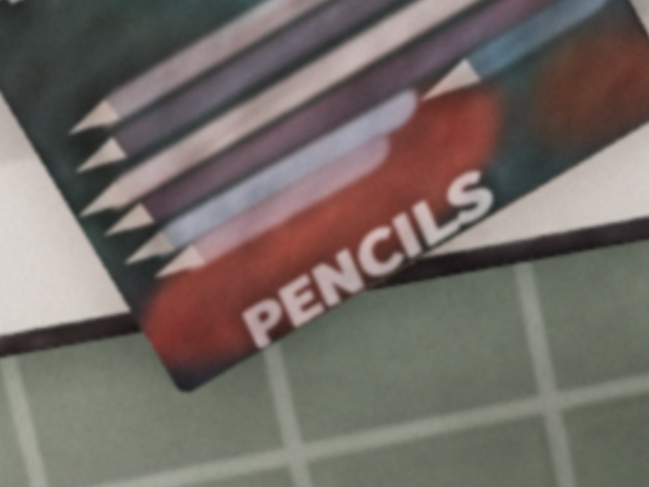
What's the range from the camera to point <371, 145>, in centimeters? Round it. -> approximately 18 centimeters
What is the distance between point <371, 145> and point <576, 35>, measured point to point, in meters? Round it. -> approximately 0.04 meters
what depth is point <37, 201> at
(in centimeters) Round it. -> approximately 20 centimeters
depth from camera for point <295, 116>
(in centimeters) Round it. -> approximately 18 centimeters
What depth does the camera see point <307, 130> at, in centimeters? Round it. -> approximately 18 centimeters
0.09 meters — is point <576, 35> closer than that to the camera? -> no
